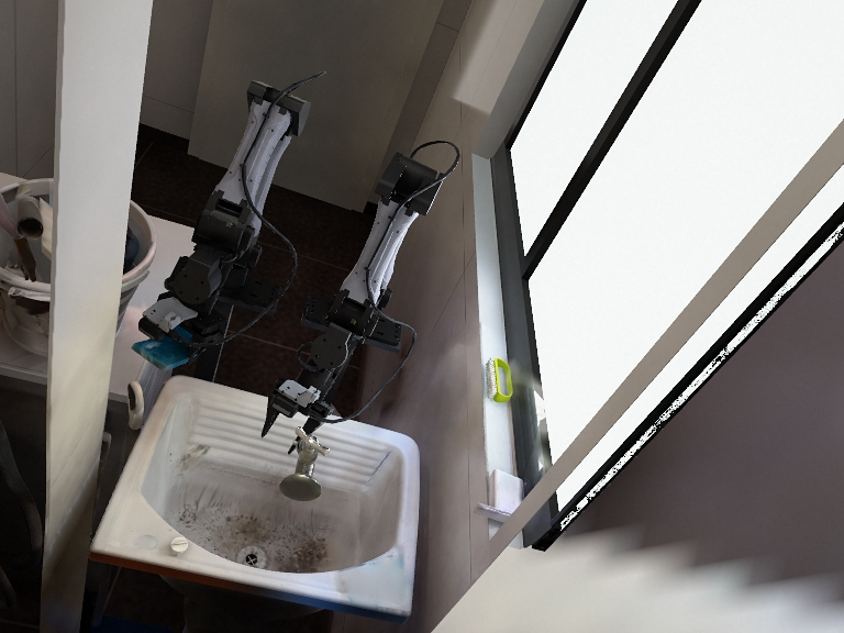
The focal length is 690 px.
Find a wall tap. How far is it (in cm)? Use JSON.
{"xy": [291, 485], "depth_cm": 91.1}
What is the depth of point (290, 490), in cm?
91.9
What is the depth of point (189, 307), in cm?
113.2
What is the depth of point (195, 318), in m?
1.135
